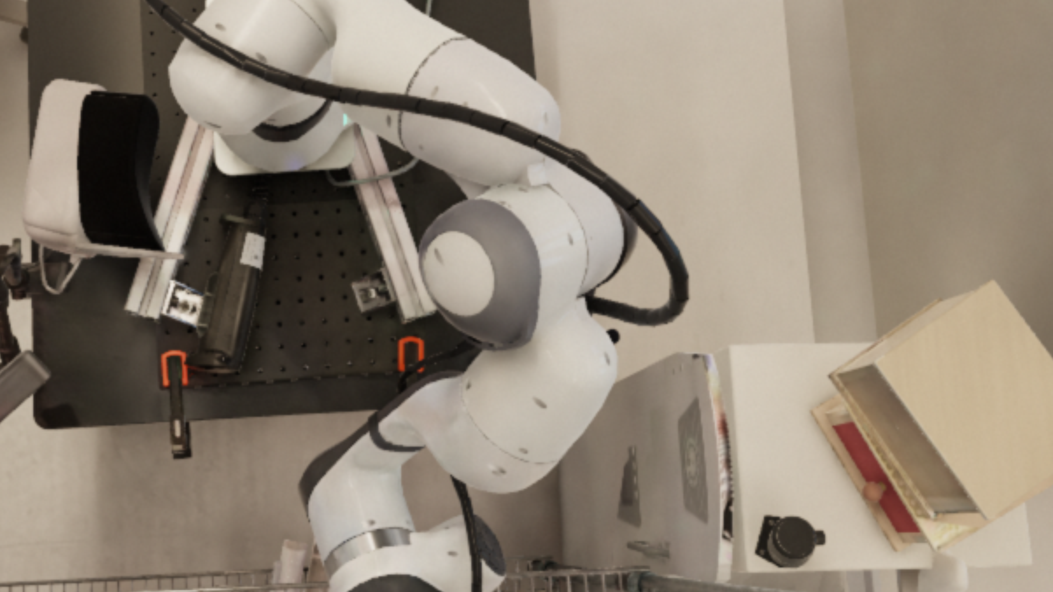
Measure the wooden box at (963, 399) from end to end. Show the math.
True size: about 20.2 cm
Opposite edges: (907, 320), (1028, 490)
Size in pixels = sqrt((1028 - 907)^2 + (490 - 320)^2) = 209 px
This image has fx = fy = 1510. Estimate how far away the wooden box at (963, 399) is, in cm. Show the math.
Depth = focal length * true size / size in pixels = 1510 * 20.2 / 209 = 145.9 cm
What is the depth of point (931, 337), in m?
1.460
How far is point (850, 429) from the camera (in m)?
1.627
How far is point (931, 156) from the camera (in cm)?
230.4
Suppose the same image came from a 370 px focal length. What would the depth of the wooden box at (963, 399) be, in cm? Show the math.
Depth = focal length * true size / size in pixels = 370 * 20.2 / 209 = 35.8 cm
